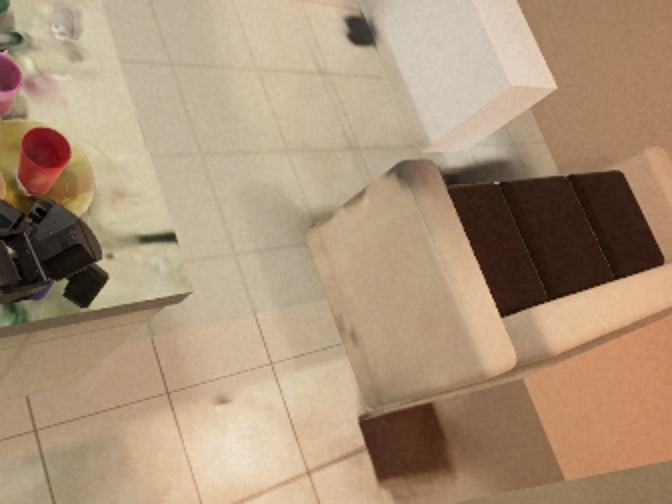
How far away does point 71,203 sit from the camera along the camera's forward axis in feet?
3.657

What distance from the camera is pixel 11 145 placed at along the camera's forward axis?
3.584 feet

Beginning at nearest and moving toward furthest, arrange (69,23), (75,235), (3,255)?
(3,255), (75,235), (69,23)

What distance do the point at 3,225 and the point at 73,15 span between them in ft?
2.359

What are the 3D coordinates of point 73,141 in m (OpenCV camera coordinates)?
(-0.525, -0.219, 1.147)

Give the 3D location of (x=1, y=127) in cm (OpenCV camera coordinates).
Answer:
(-63.1, -23.4, 107.2)

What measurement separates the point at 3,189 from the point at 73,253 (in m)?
0.286

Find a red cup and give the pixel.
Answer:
(45, 151)

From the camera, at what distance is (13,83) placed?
43.37 inches

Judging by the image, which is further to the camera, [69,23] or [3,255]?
[69,23]

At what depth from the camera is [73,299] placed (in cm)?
81.7

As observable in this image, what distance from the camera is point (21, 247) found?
0.674m

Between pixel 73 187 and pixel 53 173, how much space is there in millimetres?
124

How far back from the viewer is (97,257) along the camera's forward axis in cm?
71.6

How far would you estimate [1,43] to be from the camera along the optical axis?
116.1 cm

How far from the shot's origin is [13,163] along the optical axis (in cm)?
108.7

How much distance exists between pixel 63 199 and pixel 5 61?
26.8 centimetres

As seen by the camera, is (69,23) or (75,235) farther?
(69,23)
